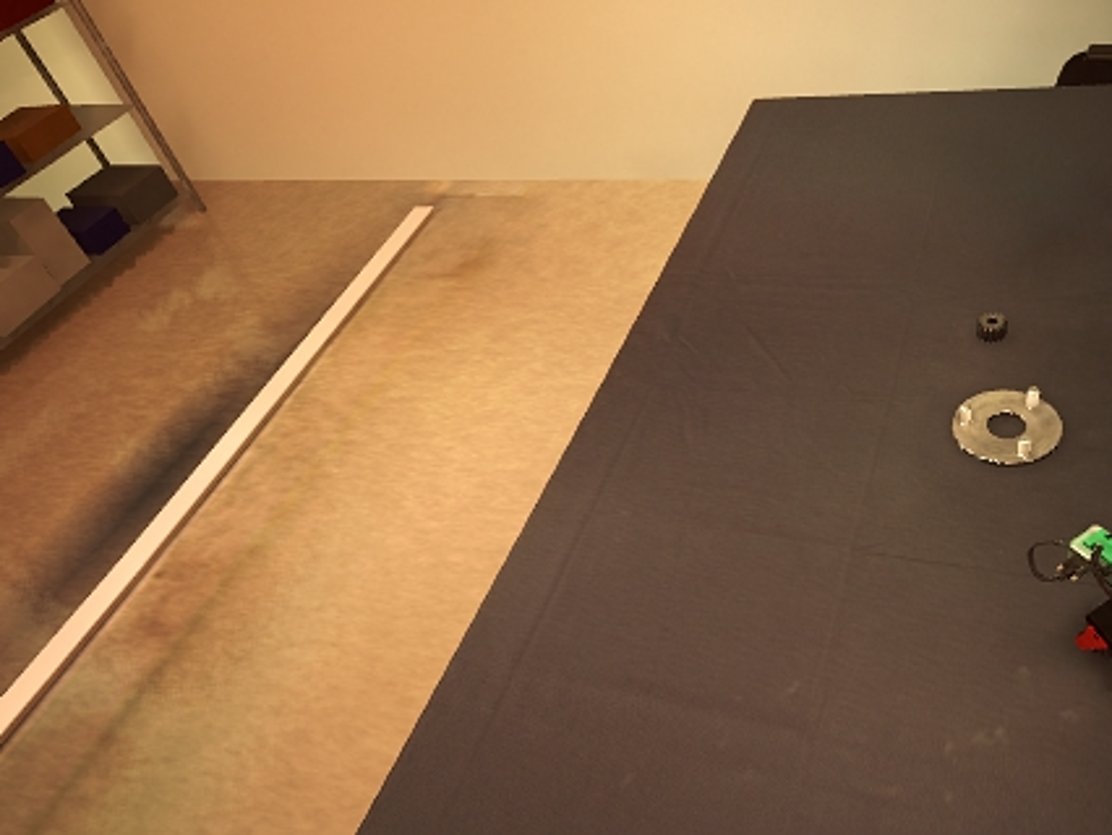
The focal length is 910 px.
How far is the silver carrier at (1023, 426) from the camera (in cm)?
115.8
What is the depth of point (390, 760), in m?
2.056
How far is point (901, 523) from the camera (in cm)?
114.5
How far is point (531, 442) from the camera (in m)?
2.736
